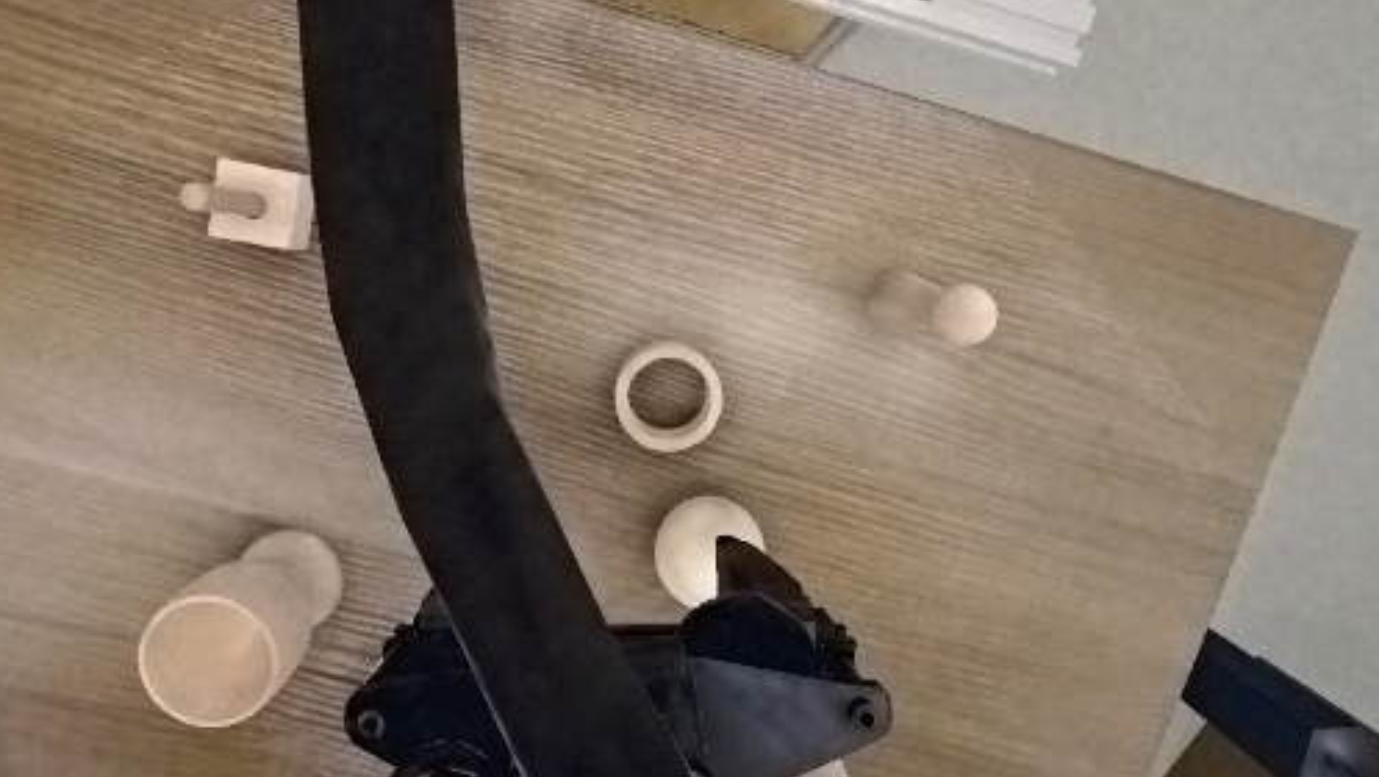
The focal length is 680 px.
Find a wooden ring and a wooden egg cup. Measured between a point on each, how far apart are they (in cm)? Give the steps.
Wooden ring: at (672, 442), depth ~ 25.7 cm
Wooden egg cup: at (245, 603), depth ~ 22.1 cm
Offset in the image plane ~ 14.9 cm
Depth offset = 25.7 - 22.1 = 3.6 cm
Straight-line distance = sqrt(offset in the image plane**2 + depth offset**2) = sqrt(14.9**2 + 3.6**2) = 15.3 cm
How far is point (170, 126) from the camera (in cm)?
26.0
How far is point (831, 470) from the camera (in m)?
0.28
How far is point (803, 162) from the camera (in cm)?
26.3
